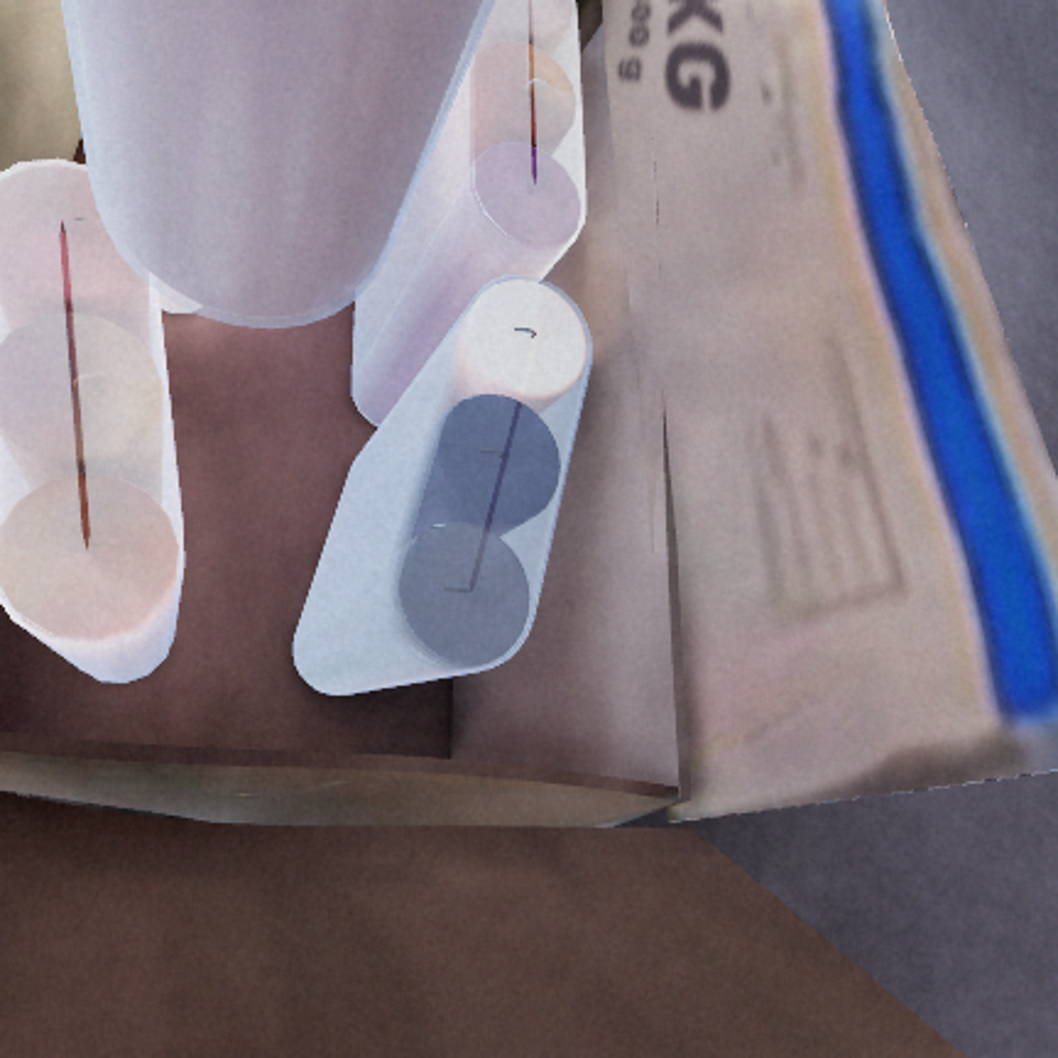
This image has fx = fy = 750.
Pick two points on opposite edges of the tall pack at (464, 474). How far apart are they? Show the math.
Physical span ~ 15.6 cm
Edge pixels: (394, 685), (531, 276)
Span in the image = sqrt((531 - 394)**2 + (685 - 276)**2) = 431 px
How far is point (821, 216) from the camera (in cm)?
23.9
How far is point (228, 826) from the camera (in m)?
0.173
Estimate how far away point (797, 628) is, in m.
0.213
